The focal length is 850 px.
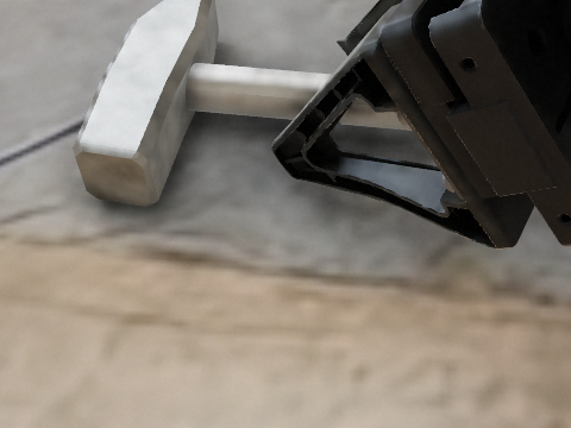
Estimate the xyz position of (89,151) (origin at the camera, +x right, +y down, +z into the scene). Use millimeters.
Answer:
(-56, -18, 246)

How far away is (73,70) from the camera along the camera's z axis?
307 mm

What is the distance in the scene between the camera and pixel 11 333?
23.5 centimetres

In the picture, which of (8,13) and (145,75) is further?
(8,13)

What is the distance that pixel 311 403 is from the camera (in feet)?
0.710

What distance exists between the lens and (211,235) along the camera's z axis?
25.4cm

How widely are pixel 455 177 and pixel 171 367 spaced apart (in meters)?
0.089

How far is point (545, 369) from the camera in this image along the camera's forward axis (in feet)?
0.721

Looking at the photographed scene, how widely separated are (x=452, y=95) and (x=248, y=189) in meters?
0.097

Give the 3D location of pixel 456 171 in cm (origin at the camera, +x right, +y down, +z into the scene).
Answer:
(4.0, -1.0, 19.7)

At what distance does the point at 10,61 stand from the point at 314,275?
14.8cm

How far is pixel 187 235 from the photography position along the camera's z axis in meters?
0.254

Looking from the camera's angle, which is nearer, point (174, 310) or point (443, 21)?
point (443, 21)

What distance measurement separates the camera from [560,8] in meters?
0.179

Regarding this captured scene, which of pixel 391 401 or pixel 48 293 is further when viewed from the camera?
pixel 48 293

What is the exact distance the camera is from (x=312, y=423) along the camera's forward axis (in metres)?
0.213

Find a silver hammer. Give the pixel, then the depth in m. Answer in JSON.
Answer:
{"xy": [129, 118], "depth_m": 0.252}
